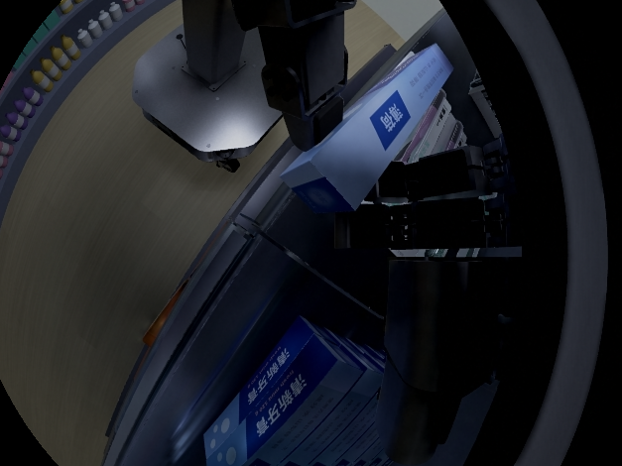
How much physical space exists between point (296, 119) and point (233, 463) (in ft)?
0.83

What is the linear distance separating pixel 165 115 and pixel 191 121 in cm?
10.1

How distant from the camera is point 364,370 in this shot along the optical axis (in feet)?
0.49

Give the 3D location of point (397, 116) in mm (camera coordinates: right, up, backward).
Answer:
(47, 64, -112)

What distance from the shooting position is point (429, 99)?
0.13m

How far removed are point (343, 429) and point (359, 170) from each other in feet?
0.66

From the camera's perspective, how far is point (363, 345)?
9.44 inches

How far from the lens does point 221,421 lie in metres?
0.17

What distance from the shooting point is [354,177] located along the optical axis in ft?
0.32

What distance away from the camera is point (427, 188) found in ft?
0.39

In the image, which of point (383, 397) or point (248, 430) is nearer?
point (383, 397)

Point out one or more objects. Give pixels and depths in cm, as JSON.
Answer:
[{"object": "toothpaste box", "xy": [262, 447], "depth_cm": 12.2}]

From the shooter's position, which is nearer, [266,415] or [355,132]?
[355,132]

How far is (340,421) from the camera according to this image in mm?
146

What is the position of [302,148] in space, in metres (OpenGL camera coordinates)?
(-0.005, 0.044, -0.117)

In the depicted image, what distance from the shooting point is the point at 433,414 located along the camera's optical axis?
33 millimetres

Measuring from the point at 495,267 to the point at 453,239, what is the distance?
0.03 meters
